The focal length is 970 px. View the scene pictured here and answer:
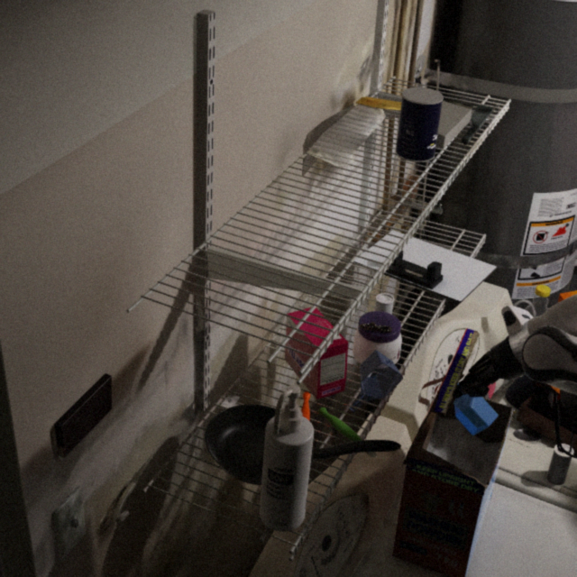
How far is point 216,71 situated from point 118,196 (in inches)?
12.81

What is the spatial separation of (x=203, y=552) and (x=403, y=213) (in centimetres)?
119.5

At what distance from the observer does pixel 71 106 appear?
4.181 feet

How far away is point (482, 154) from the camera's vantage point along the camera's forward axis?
2.765 m

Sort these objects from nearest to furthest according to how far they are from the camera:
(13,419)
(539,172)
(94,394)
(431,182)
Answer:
1. (13,419)
2. (94,394)
3. (539,172)
4. (431,182)

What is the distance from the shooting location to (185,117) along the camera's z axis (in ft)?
5.168

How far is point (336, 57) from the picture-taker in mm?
2131

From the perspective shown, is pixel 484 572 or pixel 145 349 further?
pixel 484 572

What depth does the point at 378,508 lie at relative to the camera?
2109mm

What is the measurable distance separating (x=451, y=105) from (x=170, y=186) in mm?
884

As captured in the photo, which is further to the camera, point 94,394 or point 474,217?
point 474,217

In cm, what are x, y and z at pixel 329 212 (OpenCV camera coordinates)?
(10.0, -18.6, 236.9)

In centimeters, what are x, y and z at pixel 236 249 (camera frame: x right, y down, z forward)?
(-10.2, -7.7, 191.7)

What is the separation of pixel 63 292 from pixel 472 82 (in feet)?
5.358

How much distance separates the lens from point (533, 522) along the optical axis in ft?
7.022

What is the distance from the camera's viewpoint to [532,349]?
167.2cm

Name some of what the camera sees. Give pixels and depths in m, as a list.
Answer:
- dark tin [417,122]: 1.993 m
- green utensil [343,429]: 1.879 m
- white pump bottle [277,479]: 1.601 m
- translucent blue container [372,378]: 2.035 m
- small dark spice jar [557,471]: 2.199 m

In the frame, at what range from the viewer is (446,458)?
84.69 inches
